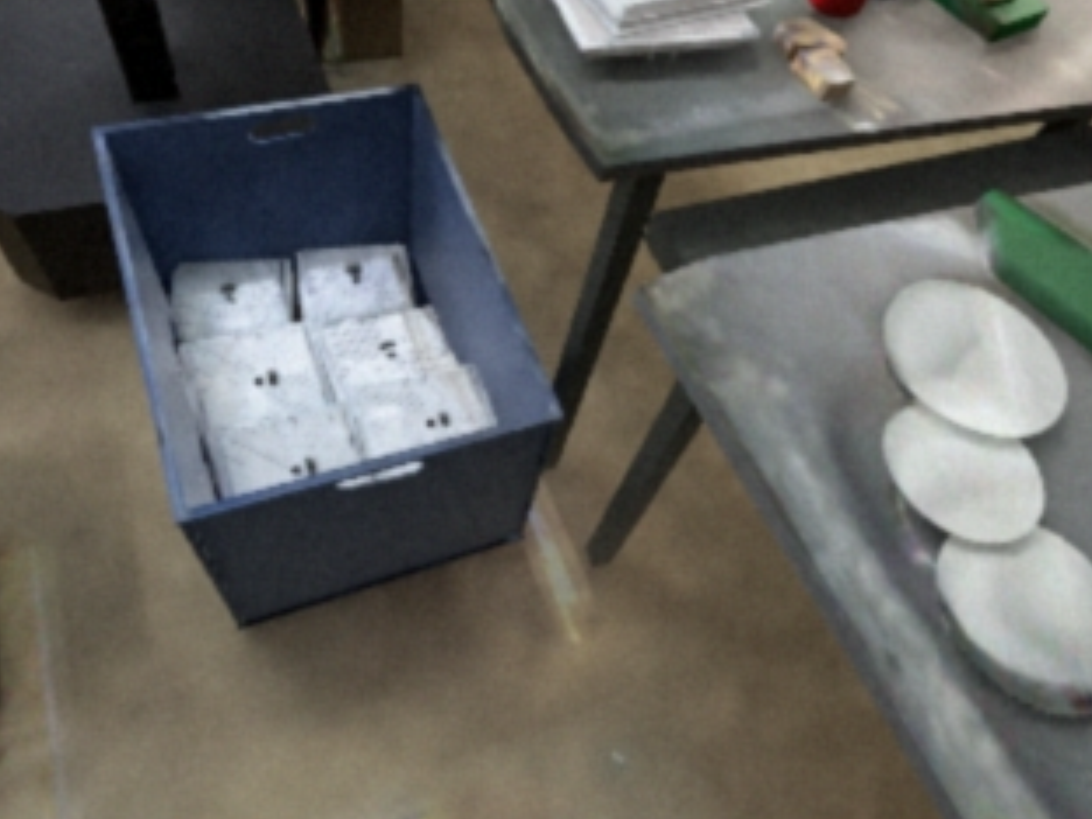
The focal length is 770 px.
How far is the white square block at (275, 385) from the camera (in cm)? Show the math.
True size ≈ 19.6 cm
Edges: (192, 404), (325, 375)
Apparent size = √((325 − 192)² + (404 − 375)²) = 136 px
Depth = focal length × true size ÷ apparent size = 770 × 19.6 ÷ 136 = 111.0 cm
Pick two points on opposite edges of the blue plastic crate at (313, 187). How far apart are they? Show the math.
True size ≈ 75.8 cm
Edges: (290, 101), (392, 580)
Apparent size = √((392 − 290)² + (580 − 101)²) = 490 px
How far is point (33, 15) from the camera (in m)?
1.458
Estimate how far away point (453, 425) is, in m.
1.136
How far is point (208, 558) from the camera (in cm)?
91.3
